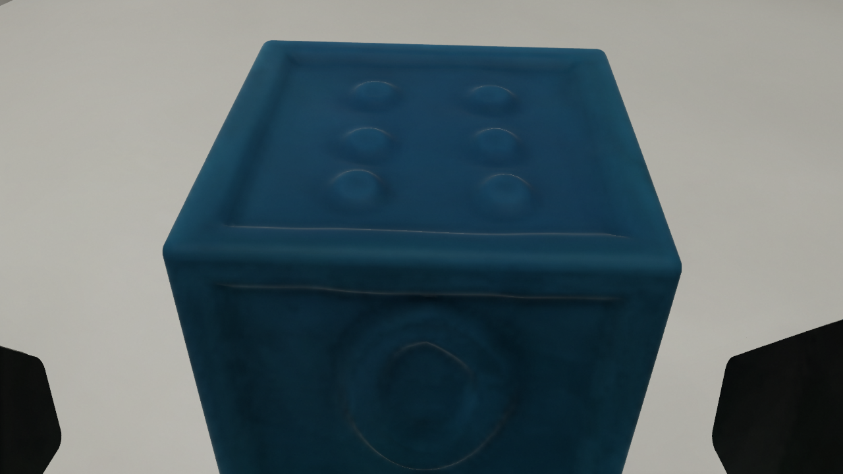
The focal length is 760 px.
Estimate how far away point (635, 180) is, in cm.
8.8
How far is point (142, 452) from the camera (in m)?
0.314
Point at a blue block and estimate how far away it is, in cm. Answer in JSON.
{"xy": [478, 191], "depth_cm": 8.9}
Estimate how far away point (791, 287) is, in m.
0.399
